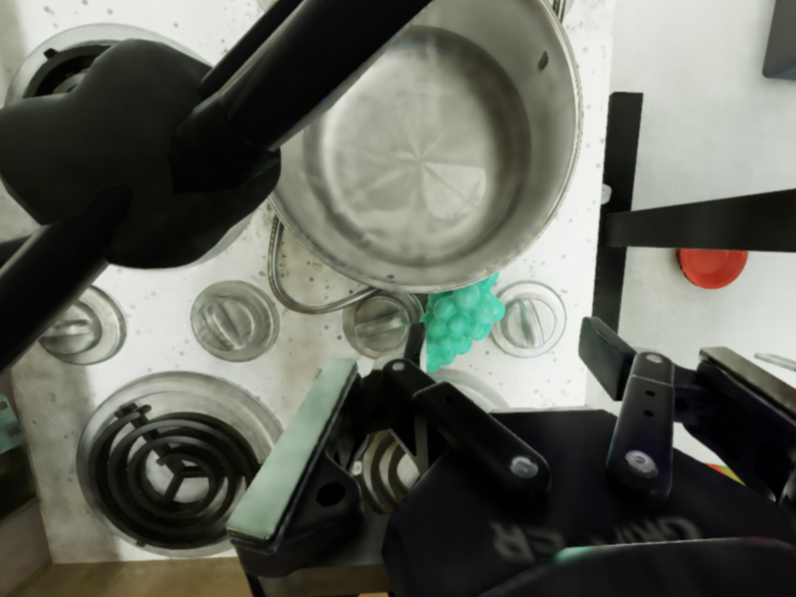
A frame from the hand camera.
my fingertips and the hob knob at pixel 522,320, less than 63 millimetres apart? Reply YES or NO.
YES

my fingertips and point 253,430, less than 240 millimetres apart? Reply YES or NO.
YES

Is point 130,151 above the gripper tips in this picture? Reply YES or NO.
YES

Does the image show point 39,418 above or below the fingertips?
below

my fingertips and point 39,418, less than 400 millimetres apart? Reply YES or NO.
YES

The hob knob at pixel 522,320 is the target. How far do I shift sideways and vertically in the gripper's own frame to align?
right by 22 millimetres; down by 14 millimetres

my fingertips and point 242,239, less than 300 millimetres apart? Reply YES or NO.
YES

